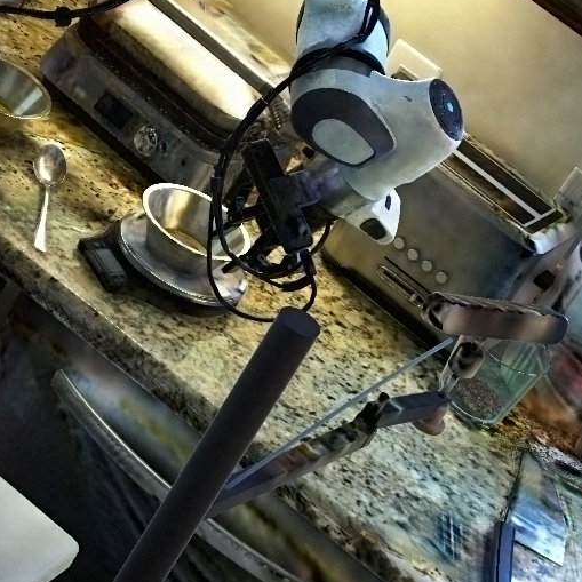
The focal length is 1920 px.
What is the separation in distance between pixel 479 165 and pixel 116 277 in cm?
53.7

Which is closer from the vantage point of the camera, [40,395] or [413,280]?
[40,395]

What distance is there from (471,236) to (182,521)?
38.20 inches

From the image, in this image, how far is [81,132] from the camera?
2446 millimetres

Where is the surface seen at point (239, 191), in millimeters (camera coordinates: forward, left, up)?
(2157, 58, 112)

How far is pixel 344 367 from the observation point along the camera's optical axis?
7.549 feet

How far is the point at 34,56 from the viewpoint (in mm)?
2546

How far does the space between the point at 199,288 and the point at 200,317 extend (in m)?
0.035

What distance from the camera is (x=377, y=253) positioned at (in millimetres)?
2437

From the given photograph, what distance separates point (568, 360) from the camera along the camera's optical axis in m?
2.388

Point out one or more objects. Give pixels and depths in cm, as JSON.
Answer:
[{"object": "silver spoon", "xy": [52, 173], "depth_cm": 231.6}, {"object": "black handled knife", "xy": [544, 524], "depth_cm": 223.3}]

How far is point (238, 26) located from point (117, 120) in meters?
0.234

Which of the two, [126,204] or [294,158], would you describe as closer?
[126,204]

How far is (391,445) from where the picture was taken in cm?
221.4

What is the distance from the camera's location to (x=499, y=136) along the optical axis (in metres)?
2.567

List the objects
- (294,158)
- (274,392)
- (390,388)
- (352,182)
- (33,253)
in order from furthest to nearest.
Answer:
(294,158)
(390,388)
(33,253)
(352,182)
(274,392)

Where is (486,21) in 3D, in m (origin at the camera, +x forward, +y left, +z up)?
(2.530, -0.257, 0.355)

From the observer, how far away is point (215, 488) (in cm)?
147.1
